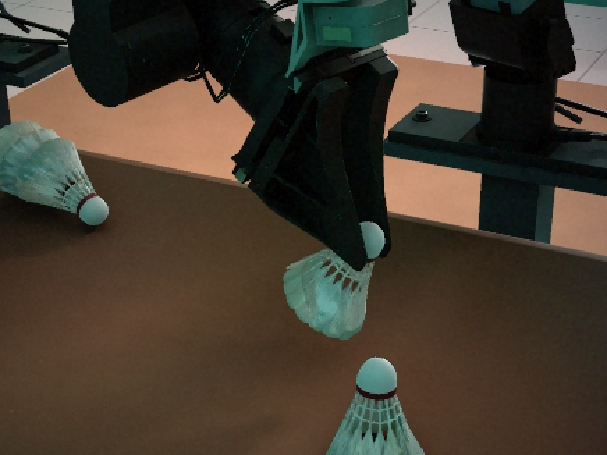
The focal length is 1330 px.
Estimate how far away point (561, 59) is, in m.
1.073
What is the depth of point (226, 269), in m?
1.002
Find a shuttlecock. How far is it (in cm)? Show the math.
Position in the image: (311, 284)
Endpoints: (292, 264), (368, 284)
Apparent size = √((368 − 292)² + (284 − 264)²) = 79 px
True size ≈ 5.3 cm
Distance from the camera = focal length × true size ÷ apparent size = 1330 × 5.3 ÷ 79 = 89.2 cm
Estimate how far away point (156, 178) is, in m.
1.153
